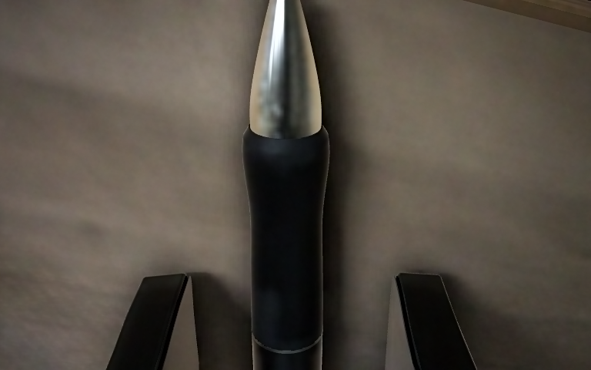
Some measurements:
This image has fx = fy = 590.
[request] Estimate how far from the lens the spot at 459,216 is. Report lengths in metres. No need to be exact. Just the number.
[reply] 0.09
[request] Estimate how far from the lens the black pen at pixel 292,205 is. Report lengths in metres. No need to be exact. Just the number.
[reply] 0.08
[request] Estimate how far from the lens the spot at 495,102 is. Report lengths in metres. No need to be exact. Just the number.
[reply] 0.08
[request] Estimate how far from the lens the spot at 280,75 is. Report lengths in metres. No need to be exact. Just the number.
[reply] 0.07
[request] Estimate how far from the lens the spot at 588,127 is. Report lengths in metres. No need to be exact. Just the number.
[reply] 0.08
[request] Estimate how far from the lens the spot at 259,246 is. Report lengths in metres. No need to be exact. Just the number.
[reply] 0.08
